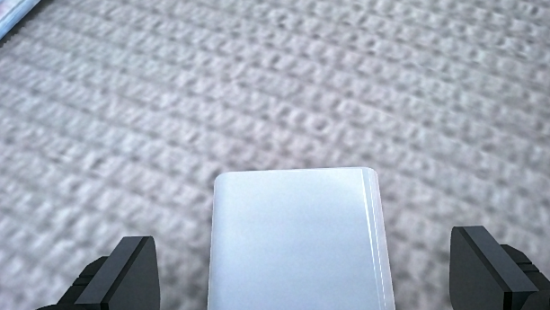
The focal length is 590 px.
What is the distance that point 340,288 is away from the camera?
0.488ft

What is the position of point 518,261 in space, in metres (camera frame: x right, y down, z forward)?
(0.054, 0.024, 0.131)

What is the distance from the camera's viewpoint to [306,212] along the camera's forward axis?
16.2 centimetres

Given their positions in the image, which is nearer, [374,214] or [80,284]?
[80,284]

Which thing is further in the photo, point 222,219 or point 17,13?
point 17,13

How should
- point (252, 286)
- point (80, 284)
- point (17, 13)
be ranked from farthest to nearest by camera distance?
point (17, 13)
point (252, 286)
point (80, 284)

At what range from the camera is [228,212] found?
16.3 cm

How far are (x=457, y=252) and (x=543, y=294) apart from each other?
0.115ft

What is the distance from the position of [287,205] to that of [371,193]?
0.079 ft

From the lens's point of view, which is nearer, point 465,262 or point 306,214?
point 465,262

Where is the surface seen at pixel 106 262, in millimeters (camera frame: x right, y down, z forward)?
(-37, 24, 131)

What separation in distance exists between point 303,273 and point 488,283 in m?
0.049

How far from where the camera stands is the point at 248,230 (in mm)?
160

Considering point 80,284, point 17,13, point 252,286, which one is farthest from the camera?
point 17,13

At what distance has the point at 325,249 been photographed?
0.155 meters

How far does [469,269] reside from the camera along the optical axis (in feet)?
0.432

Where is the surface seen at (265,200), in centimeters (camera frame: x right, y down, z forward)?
(-0.3, 1.3, 16.5)

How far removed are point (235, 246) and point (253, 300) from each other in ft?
0.053

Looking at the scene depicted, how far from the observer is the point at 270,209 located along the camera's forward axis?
0.536 ft

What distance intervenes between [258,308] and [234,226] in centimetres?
2.4

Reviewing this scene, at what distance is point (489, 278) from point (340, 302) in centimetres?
4.1

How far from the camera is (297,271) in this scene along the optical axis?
0.152 metres

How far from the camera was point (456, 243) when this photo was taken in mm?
142
